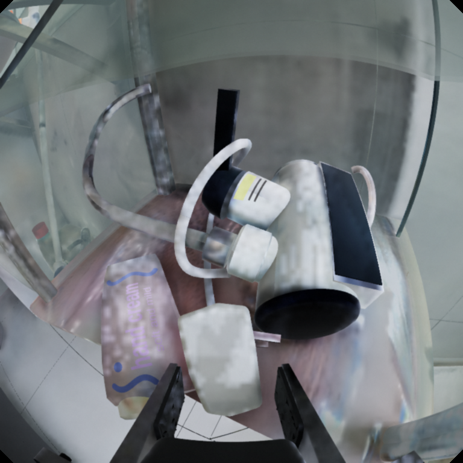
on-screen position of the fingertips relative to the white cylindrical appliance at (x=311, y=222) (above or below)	Below.
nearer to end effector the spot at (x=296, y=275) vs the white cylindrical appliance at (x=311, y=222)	The spot at (x=296, y=275).
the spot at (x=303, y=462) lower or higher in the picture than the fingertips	Lower.
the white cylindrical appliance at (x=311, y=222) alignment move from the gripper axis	Right: 5.0 cm, up: 8.7 cm.
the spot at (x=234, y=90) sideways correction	Right: 0.3 cm.
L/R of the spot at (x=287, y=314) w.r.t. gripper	Right.
